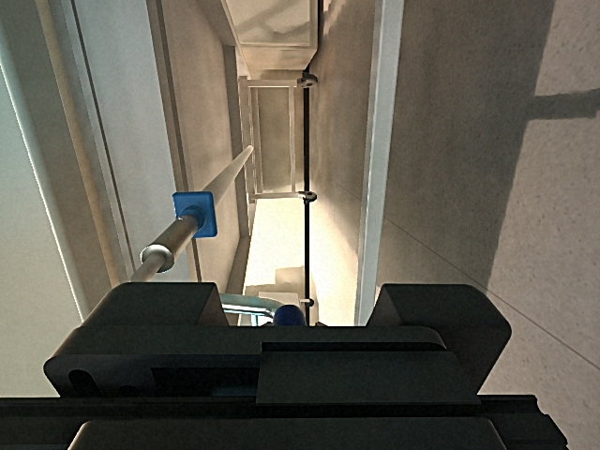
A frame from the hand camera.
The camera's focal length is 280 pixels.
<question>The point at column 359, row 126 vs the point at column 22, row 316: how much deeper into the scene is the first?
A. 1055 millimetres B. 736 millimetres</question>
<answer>B.</answer>
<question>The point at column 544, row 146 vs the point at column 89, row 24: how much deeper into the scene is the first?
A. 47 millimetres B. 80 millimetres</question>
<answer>B.</answer>
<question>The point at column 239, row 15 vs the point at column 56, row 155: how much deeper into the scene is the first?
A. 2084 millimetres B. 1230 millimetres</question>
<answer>B.</answer>
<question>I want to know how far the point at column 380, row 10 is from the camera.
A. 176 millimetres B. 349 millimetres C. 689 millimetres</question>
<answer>B.</answer>
